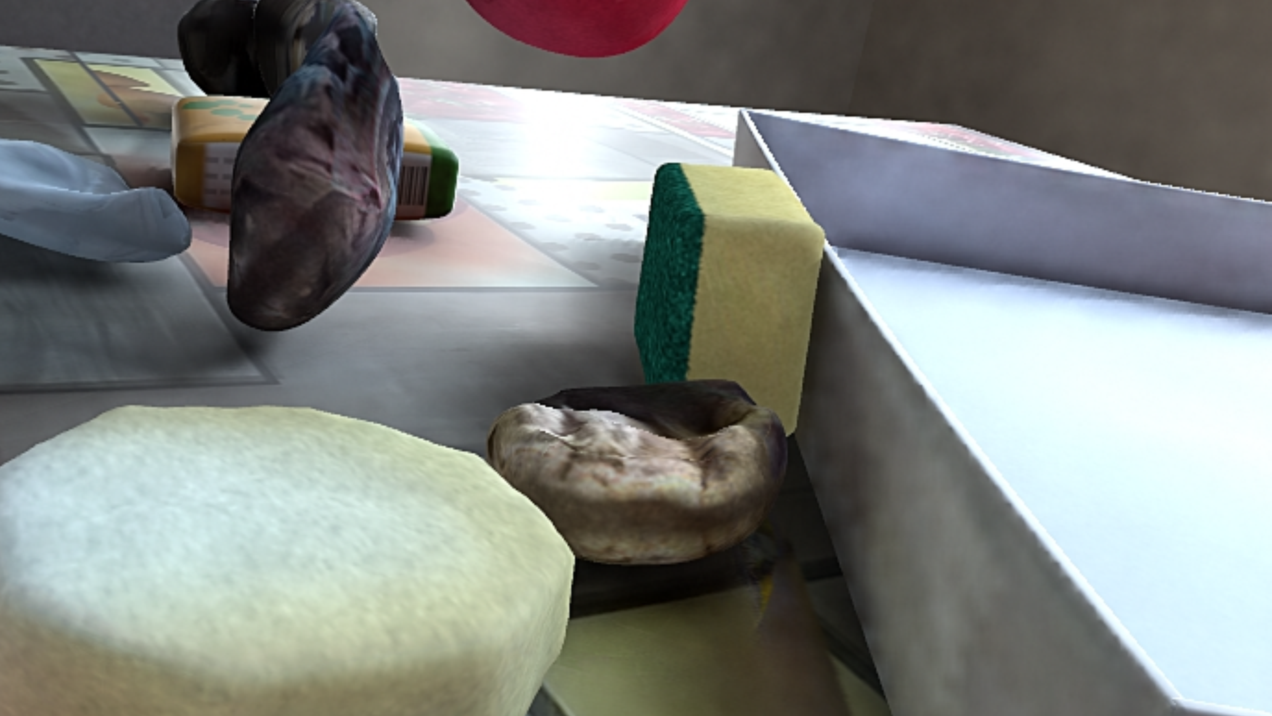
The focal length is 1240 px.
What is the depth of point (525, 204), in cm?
40.8
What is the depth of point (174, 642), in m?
0.124
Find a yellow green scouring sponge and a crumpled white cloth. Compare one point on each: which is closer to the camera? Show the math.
Yellow green scouring sponge: pixel (690, 304), depth ≈ 23.2 cm
Crumpled white cloth: pixel (71, 208), depth ≈ 26.1 cm
Depths: 23.2 < 26.1
Closer to the camera: yellow green scouring sponge
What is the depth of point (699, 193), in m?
0.249
